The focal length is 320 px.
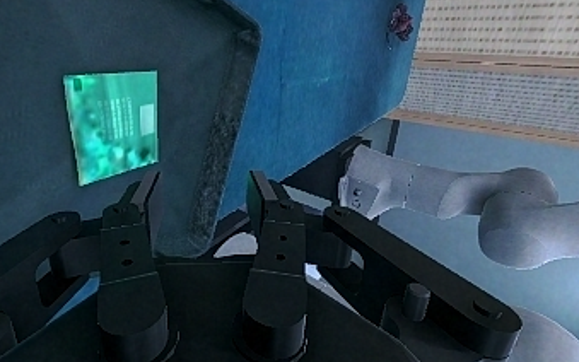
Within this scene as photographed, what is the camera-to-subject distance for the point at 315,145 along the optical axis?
0.660m

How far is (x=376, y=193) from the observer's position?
0.808 meters

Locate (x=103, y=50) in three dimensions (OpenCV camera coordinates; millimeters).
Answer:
(-157, -108, 232)

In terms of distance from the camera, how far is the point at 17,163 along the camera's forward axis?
199 millimetres

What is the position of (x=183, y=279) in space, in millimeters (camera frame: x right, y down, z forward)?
(-28, 24, 75)

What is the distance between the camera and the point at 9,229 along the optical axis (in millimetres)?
206

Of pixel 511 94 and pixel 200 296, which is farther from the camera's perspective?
pixel 511 94

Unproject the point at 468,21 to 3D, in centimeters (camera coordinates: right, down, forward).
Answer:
(65.9, -63.0, 140.0)

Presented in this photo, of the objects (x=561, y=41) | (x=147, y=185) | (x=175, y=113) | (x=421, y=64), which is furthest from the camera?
(x=421, y=64)

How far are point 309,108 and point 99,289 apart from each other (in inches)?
22.09

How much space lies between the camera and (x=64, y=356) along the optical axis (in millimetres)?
52

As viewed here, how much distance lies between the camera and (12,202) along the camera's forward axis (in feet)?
0.665

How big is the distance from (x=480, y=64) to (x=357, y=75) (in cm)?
95.2

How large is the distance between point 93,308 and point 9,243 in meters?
0.040

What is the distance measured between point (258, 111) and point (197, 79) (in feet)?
0.444

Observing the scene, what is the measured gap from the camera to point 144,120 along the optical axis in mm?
277

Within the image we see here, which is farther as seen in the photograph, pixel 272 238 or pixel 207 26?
pixel 207 26

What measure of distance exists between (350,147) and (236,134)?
53.2 centimetres

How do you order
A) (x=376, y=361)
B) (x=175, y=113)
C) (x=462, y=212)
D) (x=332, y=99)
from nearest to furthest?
(x=376, y=361), (x=175, y=113), (x=332, y=99), (x=462, y=212)

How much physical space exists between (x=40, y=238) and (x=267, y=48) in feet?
1.326

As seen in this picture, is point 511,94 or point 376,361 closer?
point 376,361

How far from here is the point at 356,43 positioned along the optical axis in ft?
2.260

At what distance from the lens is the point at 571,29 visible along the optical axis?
1.295m
